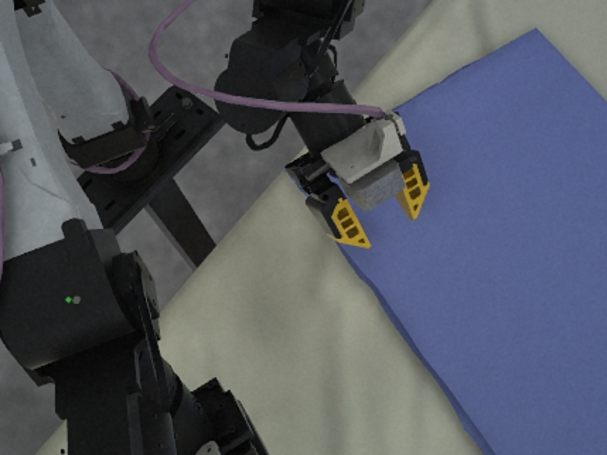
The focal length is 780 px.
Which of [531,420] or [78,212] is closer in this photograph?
[78,212]

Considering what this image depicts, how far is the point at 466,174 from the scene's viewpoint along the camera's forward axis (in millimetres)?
806

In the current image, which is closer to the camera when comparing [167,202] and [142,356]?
[142,356]

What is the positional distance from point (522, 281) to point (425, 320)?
10.0 cm

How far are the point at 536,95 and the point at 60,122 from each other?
0.49 m

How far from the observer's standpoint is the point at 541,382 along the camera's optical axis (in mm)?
720

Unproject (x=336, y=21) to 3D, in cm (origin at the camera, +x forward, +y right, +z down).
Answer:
(60.9, 2.5, -16.1)

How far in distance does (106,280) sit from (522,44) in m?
0.60

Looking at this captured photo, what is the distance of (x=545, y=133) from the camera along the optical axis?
81.8 centimetres

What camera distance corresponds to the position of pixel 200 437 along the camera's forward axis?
0.54 meters

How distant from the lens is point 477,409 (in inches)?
28.33

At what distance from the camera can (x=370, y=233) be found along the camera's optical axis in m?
0.80

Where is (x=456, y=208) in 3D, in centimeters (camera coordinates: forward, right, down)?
(79.4, 15.4, -1.9)

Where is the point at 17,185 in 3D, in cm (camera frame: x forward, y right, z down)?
(43.1, -15.9, -2.3)

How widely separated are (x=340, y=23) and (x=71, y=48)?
0.708ft

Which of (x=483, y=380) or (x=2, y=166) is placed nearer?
(x=2, y=166)

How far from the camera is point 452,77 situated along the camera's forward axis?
2.818 feet

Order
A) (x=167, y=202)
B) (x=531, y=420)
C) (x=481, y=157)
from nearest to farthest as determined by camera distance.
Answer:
(x=531, y=420) < (x=481, y=157) < (x=167, y=202)

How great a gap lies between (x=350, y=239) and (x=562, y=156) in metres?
0.26

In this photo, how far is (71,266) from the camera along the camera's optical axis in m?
0.43

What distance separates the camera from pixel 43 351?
17.28 inches

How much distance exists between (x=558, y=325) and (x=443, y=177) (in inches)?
7.25

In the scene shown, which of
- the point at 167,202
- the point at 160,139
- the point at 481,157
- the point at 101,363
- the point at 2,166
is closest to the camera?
the point at 2,166
